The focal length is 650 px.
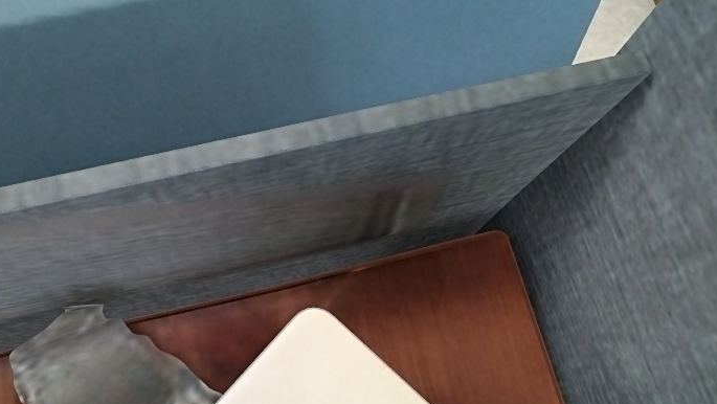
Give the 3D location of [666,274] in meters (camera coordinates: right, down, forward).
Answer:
(0.092, 0.022, 0.205)

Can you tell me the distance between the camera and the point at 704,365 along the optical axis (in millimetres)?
198

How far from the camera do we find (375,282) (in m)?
0.285

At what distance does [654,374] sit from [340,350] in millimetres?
114

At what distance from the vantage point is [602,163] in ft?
0.740

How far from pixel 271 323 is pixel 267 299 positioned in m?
0.011

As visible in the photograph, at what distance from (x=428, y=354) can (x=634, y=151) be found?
0.390 ft

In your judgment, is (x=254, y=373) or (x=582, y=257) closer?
(x=254, y=373)

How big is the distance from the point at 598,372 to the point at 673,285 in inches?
2.85

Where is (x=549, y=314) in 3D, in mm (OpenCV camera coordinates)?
(83, 50, 296)

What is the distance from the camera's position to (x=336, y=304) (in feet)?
0.919

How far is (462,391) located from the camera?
0.272 m

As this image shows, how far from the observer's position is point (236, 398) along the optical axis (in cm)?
16.8

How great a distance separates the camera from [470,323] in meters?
0.282

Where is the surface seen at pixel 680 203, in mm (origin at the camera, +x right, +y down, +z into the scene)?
(90, 0, 191)

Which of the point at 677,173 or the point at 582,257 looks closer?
the point at 677,173

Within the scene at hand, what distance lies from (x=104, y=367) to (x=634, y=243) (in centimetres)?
20.6

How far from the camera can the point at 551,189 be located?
0.266m

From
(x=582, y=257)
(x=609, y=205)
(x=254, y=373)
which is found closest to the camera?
(x=254, y=373)

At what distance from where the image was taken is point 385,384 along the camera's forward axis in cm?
17.3

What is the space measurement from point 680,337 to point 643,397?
0.129ft

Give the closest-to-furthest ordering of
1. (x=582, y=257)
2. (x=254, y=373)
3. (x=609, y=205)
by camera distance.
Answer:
1. (x=254, y=373)
2. (x=609, y=205)
3. (x=582, y=257)

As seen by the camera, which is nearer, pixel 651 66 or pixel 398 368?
pixel 651 66
